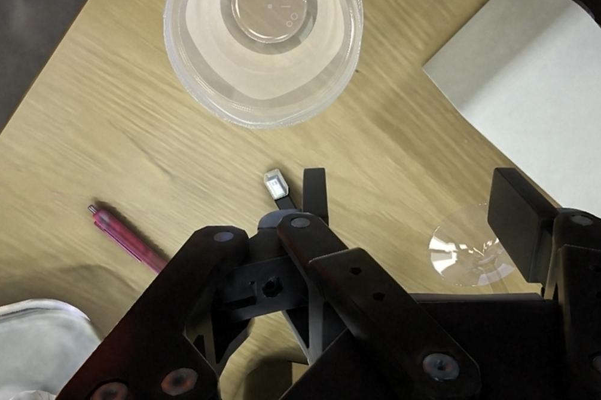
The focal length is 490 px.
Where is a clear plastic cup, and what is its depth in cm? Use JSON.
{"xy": [287, 36], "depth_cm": 28.6}
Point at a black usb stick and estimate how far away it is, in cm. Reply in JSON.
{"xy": [280, 199], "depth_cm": 32.9}
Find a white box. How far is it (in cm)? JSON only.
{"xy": [583, 86], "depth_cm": 25.1}
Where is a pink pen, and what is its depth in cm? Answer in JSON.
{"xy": [124, 235], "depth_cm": 33.9}
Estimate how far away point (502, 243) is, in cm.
15.8
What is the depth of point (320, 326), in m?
0.101
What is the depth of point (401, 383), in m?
0.072
